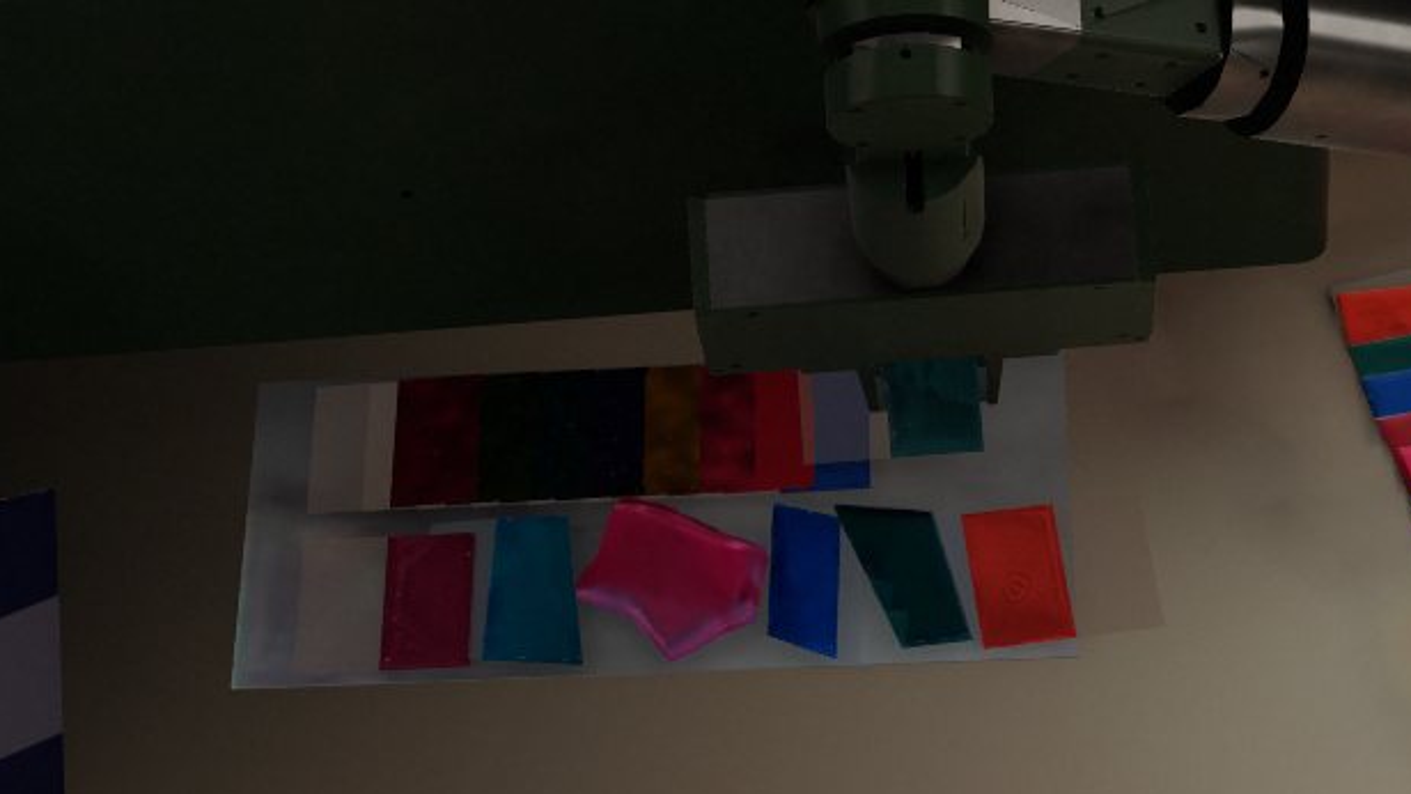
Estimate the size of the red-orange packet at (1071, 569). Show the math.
Actual span ≈ 6.6 cm
Endpoints: (973, 582), (1151, 559)
Span in pixels = √((1151 − 973)² + (582 − 559)²) = 179 px
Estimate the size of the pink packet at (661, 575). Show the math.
Actual span ≈ 6.6 cm
Endpoints: (601, 544), (754, 623)
Span in pixels = √((754 − 601)² + (623 − 544)²) = 172 px
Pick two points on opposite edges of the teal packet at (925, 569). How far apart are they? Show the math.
Actual span ≈ 4.0 cm
Endpoints: (867, 579), (968, 562)
Span in pixels = √((968 − 867)² + (579 − 562)²) = 102 px
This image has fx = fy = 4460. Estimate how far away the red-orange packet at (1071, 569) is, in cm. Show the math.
Distance = focal length × actual span ÷ span in pixels = 4460 × 6.6 ÷ 179 = 164.4 cm
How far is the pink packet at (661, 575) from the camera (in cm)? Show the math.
Distance = focal length × actual span ÷ span in pixels = 4460 × 6.6 ÷ 172 = 171.1 cm
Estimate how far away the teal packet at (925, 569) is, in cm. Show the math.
Distance = focal length × actual span ÷ span in pixels = 4460 × 4.0 ÷ 102 = 174.9 cm
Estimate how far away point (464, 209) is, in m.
1.612
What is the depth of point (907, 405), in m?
1.639
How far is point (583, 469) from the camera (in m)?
1.679
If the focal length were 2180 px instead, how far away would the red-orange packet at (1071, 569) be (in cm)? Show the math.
Distance = focal length × actual span ÷ span in pixels = 2180 × 6.6 ÷ 179 = 80.4 cm
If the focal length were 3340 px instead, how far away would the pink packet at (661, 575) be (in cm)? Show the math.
Distance = focal length × actual span ÷ span in pixels = 3340 × 6.6 ÷ 172 = 128.2 cm
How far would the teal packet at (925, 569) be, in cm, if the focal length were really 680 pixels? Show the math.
Distance = focal length × actual span ÷ span in pixels = 680 × 4.0 ÷ 102 = 26.7 cm
